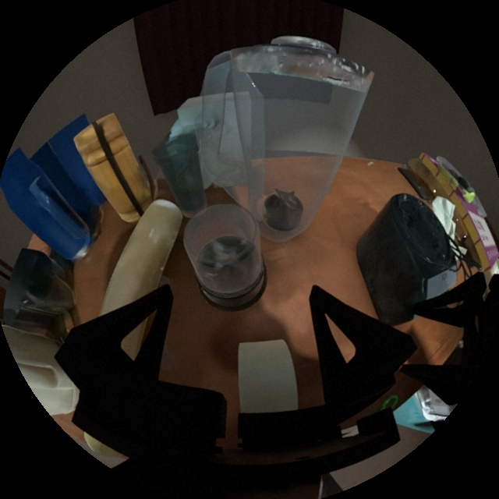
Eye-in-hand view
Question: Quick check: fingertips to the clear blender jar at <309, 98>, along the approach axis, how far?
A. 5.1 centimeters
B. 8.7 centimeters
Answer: A

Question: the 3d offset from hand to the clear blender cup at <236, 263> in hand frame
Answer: left 0.4 centimeters; up 0.4 centimeters; forward 3.0 centimeters

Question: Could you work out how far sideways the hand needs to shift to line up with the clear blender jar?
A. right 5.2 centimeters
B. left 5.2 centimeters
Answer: A

